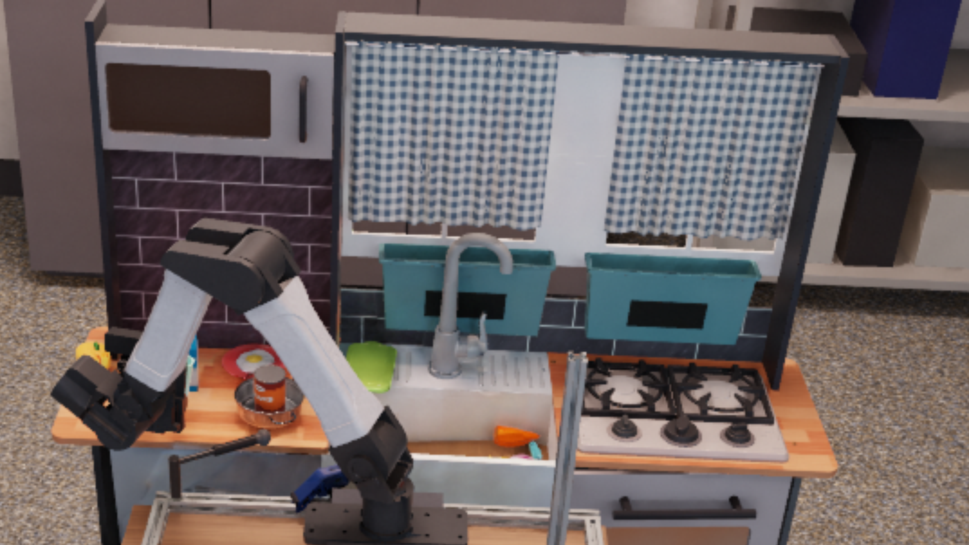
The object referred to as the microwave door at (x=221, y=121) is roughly 0.32 meters long.
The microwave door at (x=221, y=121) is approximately 0.15 meters in width.
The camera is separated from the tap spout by 2.04 meters.
